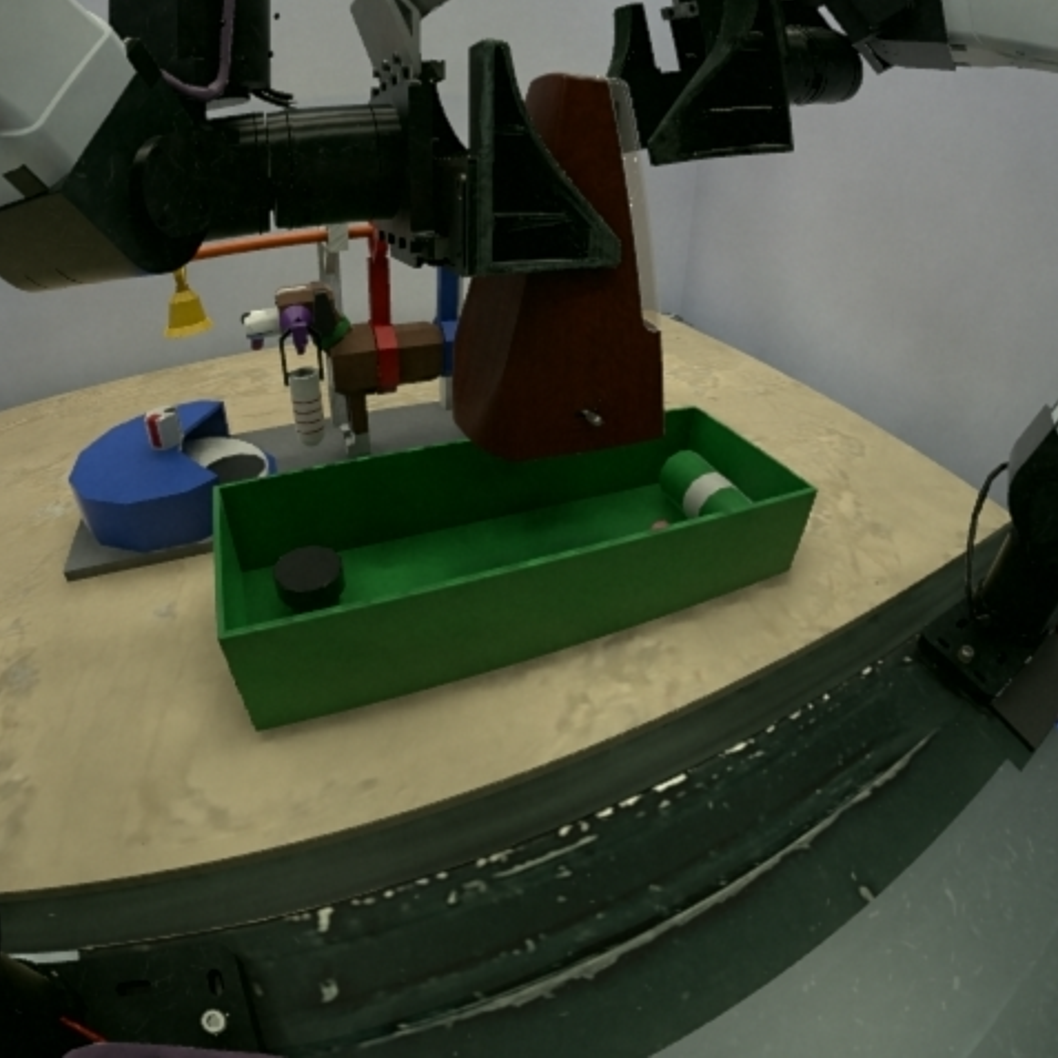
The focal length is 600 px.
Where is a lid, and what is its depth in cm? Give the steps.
Pixel: (322, 586)
Edges: (275, 586), (343, 571)
Apparent size = √((343 - 275)² + (586 - 571)²) = 70 px
True size ≈ 4.1 cm
Distance from the camera = focal length · true size / apparent size = 600 · 4.1 / 70 = 35.1 cm
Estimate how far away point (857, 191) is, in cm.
60.7
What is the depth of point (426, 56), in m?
0.630
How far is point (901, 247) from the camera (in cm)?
57.7
